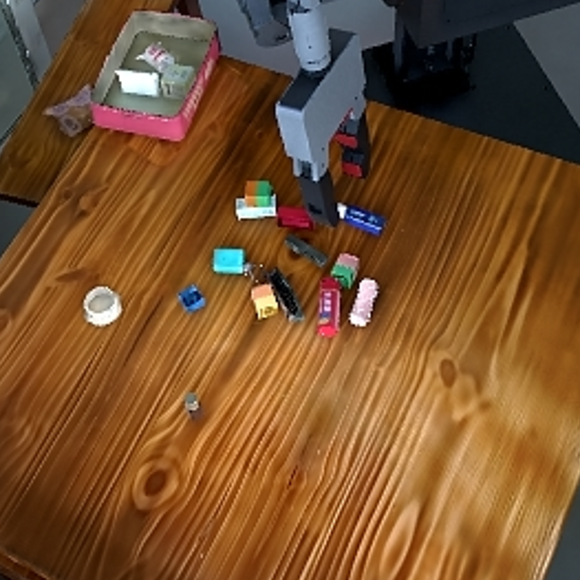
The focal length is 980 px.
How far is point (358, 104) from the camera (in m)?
1.529
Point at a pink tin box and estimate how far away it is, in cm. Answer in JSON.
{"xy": [181, 45], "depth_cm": 193.0}
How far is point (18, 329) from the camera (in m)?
1.644
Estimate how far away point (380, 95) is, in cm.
224.3
